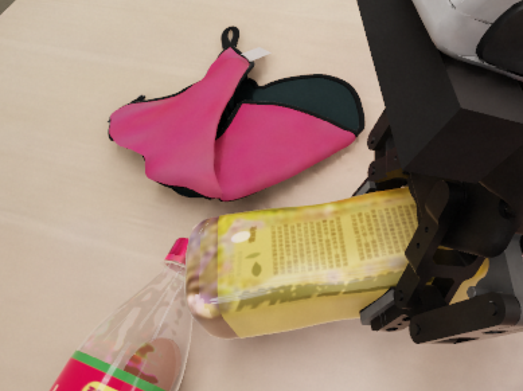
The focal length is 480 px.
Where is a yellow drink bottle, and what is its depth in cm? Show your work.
Location: (235, 277)
Endpoints: (293, 206), (311, 324)
Span in pixels = √((311 - 293)² + (324 - 206)²) = 119 px
Physical span ≈ 6.6 cm
Distance from the camera = focal length × physical span / span in pixels = 480 × 6.6 / 119 = 26.6 cm
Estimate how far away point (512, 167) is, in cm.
16.2
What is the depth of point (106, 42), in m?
0.51
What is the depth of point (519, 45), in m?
0.11
